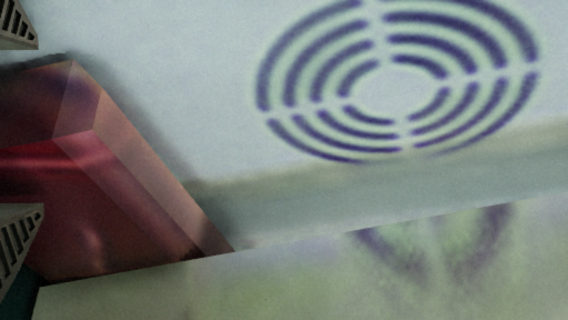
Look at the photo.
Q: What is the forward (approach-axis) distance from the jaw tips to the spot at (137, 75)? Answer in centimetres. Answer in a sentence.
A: To be level with the spot at (137, 75), the gripper must still advance 1.7 cm.
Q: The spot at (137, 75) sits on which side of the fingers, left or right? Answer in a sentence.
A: From the hand's current position, the spot at (137, 75) is to the right.
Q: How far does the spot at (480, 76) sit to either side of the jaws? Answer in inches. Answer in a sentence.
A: To be in line with the spot at (480, 76), the fingertips should slide 5.8 in to the right.
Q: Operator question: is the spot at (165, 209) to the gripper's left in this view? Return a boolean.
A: false
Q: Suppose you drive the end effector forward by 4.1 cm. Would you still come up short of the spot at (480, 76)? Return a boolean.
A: false
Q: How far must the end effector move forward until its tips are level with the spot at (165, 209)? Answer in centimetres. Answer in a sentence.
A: The along-axis distance from the fingertips to the spot at (165, 209) works out to 2.8 cm.
